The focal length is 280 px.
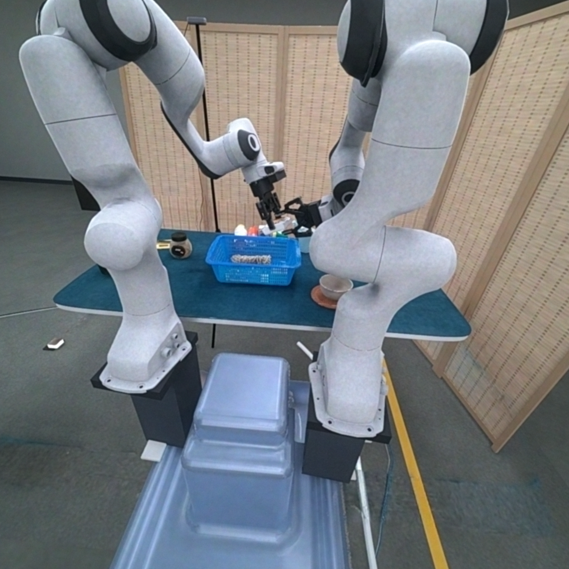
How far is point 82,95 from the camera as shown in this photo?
0.41m

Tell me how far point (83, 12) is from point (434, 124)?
508mm

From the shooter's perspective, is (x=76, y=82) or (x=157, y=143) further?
(x=157, y=143)

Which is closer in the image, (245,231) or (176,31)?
(176,31)

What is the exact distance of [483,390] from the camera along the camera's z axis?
1437 mm

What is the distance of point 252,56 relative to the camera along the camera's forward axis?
1550 millimetres

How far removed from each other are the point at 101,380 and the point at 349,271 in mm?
599

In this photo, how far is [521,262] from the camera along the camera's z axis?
48.05 inches

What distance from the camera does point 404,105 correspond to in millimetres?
344

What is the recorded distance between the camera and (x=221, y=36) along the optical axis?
1513 mm

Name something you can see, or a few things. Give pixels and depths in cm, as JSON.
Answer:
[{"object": "blue basket", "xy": [215, 258], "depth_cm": 107.6}]

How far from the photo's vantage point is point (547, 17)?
1080mm

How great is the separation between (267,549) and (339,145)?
42.06 inches

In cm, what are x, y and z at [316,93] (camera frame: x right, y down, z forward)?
(18.3, -110.4, 159.7)

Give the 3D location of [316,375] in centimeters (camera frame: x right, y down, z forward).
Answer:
(7.8, 22.1, 68.0)

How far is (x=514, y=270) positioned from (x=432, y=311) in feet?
1.93

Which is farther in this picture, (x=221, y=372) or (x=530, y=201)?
(x=530, y=201)

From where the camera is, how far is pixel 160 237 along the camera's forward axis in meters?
1.39
